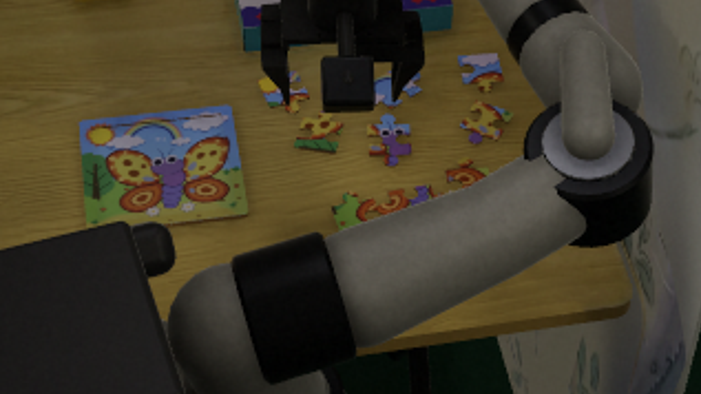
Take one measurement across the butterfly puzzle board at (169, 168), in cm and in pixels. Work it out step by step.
Real span ≈ 14.9 cm
Edges: (84, 178), (240, 161)
Span in the image = √((240 − 84)² + (178 − 161)²) = 157 px
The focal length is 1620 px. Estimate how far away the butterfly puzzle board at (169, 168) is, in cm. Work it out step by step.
Distance from the camera = focal length × real span ÷ span in the image = 1620 × 14.9 ÷ 157 = 153.7 cm
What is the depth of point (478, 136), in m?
1.62
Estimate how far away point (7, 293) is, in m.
0.84
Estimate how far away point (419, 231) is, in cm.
104.9
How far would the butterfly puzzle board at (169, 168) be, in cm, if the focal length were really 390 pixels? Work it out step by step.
Distance from the camera = focal length × real span ÷ span in the image = 390 × 14.9 ÷ 157 = 37.0 cm
